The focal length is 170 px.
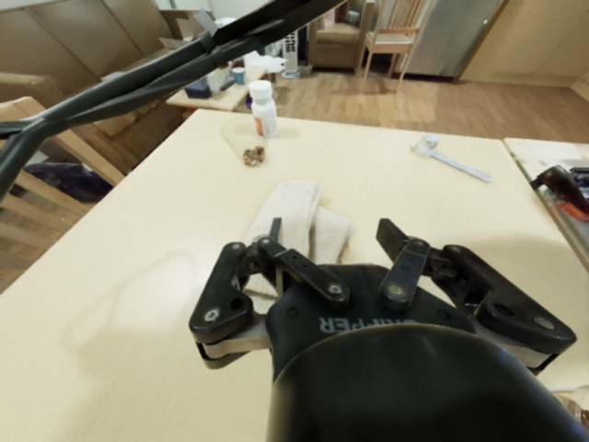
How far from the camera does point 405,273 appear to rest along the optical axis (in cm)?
8.1

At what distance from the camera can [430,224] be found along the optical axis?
274 mm

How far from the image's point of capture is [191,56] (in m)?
0.061

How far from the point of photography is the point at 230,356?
0.243ft

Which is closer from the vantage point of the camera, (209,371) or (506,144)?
(209,371)

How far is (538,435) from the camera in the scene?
0.084 ft

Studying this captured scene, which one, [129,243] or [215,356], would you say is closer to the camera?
[215,356]

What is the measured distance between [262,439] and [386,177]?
1.269 ft

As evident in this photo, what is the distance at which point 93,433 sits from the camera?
16.2 cm

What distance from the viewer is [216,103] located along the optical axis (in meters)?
1.222

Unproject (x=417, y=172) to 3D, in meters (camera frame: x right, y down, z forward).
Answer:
(0.236, -0.093, 0.336)

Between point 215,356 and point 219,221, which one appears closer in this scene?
point 215,356

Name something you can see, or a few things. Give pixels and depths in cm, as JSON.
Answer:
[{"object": "clear cup", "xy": [255, 143], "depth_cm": 29.6}, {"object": "white cylinder", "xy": [262, 87], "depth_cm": 32.8}, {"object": "grey measuring scoop", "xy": [431, 144], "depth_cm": 34.1}]

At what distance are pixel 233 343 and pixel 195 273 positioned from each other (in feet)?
0.674

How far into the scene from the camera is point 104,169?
429mm

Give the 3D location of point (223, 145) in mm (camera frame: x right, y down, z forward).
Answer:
(-162, -173, 397)

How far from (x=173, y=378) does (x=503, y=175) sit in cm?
59.3

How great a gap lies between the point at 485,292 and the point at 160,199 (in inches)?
16.13
